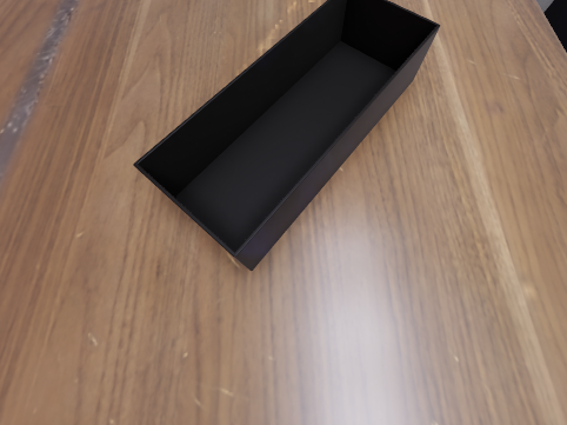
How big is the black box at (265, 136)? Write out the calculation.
True size ≈ 21.2 cm
Edge pixels: (191, 218), (389, 1)
Apparent size = √((389 − 191)² + (218 − 1)²) = 294 px
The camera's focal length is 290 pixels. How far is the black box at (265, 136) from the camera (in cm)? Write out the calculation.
Distance = focal length × true size / apparent size = 290 × 21.2 / 294 = 20.9 cm
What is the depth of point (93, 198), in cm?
20.3
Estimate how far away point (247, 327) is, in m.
0.167
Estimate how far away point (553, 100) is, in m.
0.234
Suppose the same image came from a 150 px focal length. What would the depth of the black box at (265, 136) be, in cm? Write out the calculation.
Distance = focal length × true size / apparent size = 150 × 21.2 / 294 = 10.8 cm
